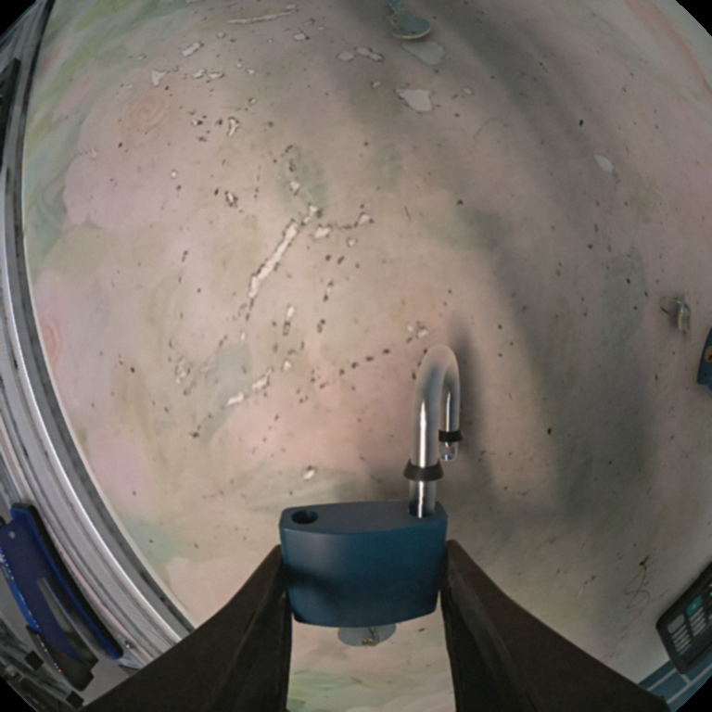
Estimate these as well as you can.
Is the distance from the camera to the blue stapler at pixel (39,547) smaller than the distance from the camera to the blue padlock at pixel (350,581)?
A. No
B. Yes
A. No
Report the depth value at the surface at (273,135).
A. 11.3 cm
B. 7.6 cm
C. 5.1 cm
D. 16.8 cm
A. 11.3 cm
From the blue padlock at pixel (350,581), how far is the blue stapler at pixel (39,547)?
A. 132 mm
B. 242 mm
B. 242 mm
